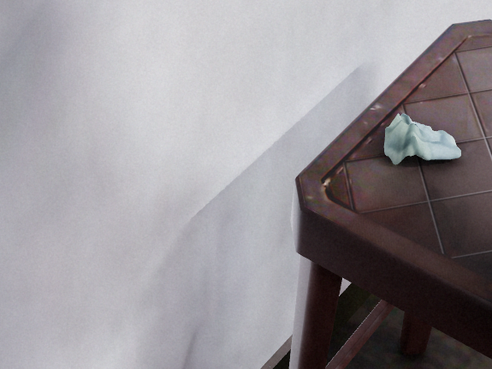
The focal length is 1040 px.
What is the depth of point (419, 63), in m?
1.042
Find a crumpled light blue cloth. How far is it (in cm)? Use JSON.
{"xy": [396, 144], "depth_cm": 92.5}
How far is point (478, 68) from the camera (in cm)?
103.2
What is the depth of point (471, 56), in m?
1.048
